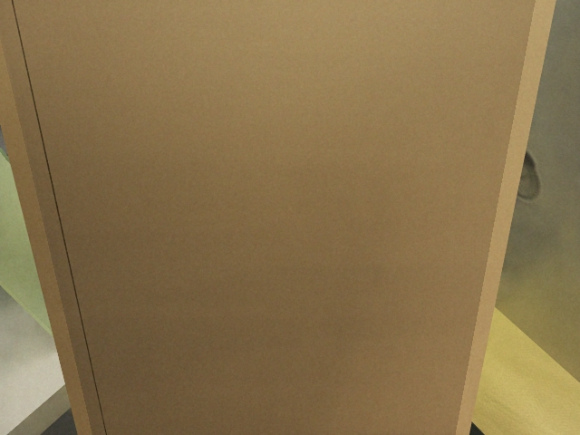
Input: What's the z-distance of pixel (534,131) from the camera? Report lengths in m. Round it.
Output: 0.27 metres.
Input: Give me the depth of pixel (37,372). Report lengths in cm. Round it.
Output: 27 centimetres.
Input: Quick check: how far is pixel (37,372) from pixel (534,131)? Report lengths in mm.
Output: 301 millimetres.
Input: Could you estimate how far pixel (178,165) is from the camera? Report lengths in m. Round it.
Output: 0.04 metres.
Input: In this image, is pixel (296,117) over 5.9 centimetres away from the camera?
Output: No.
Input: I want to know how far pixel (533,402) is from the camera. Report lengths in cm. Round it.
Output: 49 centimetres.
